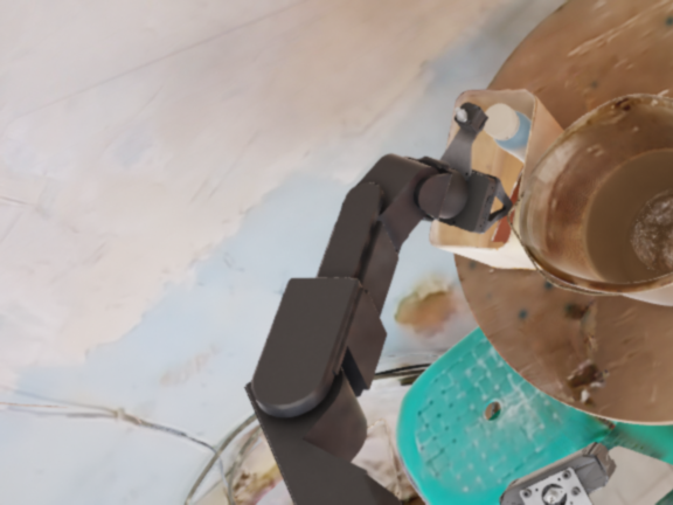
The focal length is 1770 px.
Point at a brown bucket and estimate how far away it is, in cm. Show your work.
Pixel: (631, 223)
Edge pixels: (615, 295), (642, 94)
Size in pixels = √((642 - 615)² + (295 - 94)²) = 203 px
Physical size ≈ 23.6 cm
Depth = focal length · physical size / size in pixels = 1770 · 23.6 / 203 = 205.8 cm
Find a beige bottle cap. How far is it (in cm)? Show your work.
Pixel: (500, 112)
Edge pixels: (500, 104), (500, 139)
Size in pixels = 139 - 104 = 35 px
Physical size ≈ 4.2 cm
Depth = focal length · physical size / size in pixels = 1770 · 4.2 / 35 = 212.4 cm
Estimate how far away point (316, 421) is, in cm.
171.5
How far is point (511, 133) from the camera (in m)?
2.110
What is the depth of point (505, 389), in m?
2.497
